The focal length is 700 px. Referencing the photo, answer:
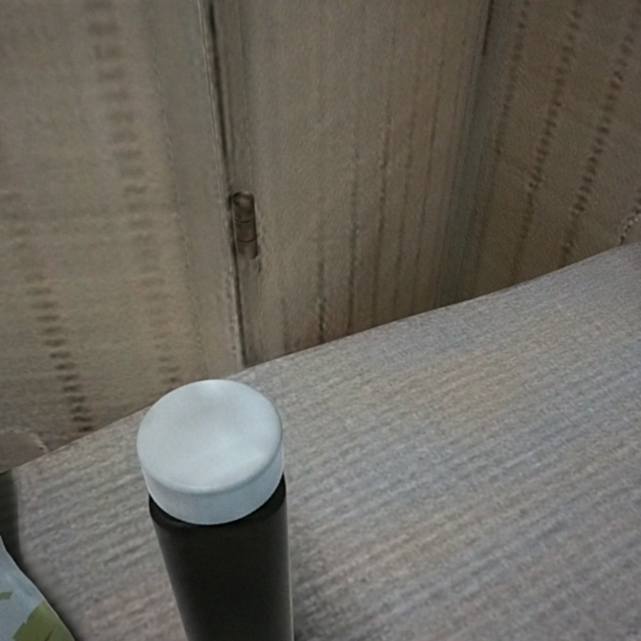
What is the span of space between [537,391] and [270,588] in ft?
0.88

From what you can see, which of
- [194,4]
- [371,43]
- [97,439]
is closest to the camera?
[194,4]

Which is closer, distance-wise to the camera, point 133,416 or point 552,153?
point 133,416

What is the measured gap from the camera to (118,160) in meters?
0.37

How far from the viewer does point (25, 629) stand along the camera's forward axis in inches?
11.30

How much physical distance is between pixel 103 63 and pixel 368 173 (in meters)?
0.28

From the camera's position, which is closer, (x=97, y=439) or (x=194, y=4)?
(x=194, y=4)

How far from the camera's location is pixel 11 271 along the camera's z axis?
411 mm

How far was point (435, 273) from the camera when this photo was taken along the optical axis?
937mm

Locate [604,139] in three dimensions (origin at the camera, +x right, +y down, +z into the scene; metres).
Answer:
(0.283, -0.180, 0.697)

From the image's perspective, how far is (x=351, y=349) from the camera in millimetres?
468

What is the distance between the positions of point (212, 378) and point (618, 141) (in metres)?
0.47

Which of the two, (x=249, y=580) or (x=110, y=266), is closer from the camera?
(x=249, y=580)

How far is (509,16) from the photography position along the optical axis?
73.5 cm

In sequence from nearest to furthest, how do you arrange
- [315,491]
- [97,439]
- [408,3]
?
[315,491] < [97,439] < [408,3]

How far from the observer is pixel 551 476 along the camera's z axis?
15.43 inches

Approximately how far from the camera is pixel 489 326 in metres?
0.49

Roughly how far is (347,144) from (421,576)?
1.017ft

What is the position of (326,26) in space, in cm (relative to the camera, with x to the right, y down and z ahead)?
(0.4, -18.2, 43.3)

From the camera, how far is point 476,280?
3.088 ft

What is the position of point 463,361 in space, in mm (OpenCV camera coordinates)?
(94, 27, 460)

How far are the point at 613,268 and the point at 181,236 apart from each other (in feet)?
1.09

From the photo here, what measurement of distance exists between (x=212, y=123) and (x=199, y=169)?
28 mm
